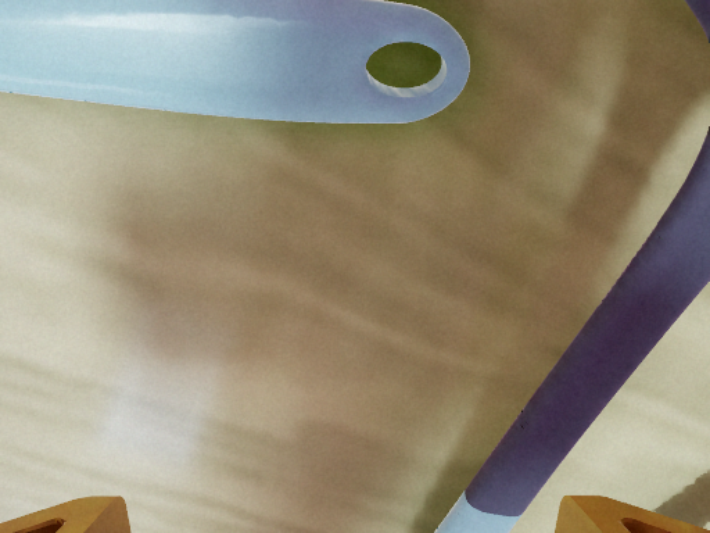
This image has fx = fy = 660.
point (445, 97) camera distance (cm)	12.5
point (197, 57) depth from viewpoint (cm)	11.6
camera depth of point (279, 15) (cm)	11.4
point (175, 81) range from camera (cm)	11.7
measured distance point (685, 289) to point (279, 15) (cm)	8.4
